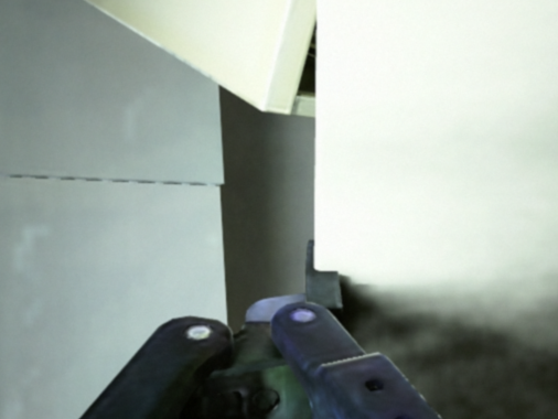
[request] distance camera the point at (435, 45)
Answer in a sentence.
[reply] The point at (435, 45) appears at a camera distance of 13.5 centimetres.
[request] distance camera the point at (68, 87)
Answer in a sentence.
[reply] The point at (68, 87) appears at a camera distance of 99.7 centimetres.
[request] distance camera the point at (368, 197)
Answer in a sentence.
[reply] The point at (368, 197) appears at a camera distance of 14.0 centimetres.
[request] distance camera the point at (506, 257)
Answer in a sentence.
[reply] The point at (506, 257) appears at a camera distance of 13.9 centimetres.
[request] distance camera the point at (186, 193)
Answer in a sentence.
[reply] The point at (186, 193) appears at a camera distance of 108.9 centimetres.
